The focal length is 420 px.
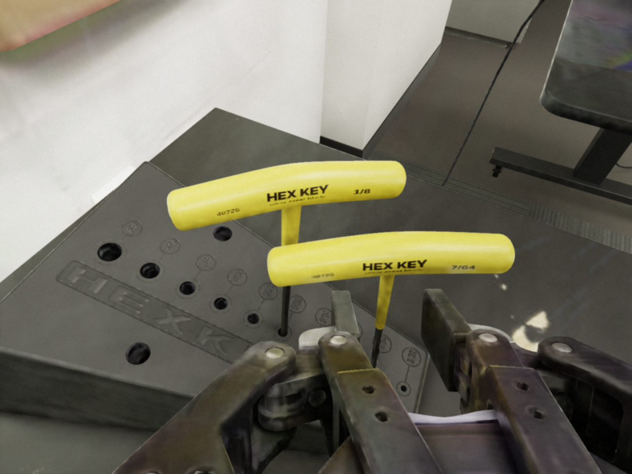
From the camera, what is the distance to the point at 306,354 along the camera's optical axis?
0.411 feet

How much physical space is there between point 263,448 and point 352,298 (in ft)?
0.474

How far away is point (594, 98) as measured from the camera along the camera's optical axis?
387 mm

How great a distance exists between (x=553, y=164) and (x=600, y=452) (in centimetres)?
145.8

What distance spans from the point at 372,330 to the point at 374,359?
28mm

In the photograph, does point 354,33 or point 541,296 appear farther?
point 354,33

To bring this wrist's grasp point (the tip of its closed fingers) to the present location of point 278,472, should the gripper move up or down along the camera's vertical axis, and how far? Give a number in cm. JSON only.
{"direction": "down", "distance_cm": 7.6}

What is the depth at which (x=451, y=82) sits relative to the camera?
185.1 centimetres

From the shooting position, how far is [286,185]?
0.130 meters

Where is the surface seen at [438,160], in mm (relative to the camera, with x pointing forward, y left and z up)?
(1500, -437, 273)

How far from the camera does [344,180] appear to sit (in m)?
0.136

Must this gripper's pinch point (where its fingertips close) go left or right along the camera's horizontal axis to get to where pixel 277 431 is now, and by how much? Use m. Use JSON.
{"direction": "left", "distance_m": 0.038}

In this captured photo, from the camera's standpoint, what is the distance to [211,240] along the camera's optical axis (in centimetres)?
22.9

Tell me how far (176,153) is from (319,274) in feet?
0.789

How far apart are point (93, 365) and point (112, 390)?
14 mm

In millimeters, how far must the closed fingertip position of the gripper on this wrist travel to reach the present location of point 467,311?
101

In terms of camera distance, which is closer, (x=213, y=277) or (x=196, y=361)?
(x=196, y=361)

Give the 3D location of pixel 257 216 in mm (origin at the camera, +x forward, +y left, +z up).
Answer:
(291, 40, 14)

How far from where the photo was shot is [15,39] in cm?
41.6

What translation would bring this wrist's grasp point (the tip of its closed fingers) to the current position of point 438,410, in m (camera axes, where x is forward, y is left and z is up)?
(0.042, -0.034, -0.056)

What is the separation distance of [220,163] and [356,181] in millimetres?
211

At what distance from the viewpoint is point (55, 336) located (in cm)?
18.4

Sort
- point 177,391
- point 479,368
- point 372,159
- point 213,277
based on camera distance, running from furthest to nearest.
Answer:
point 372,159 → point 213,277 → point 177,391 → point 479,368

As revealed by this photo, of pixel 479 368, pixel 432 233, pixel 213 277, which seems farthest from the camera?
pixel 213 277

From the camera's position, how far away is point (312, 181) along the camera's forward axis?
13.2 centimetres

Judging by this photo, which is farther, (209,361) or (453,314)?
(209,361)

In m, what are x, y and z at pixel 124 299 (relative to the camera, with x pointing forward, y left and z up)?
(0.200, 0.091, -0.030)
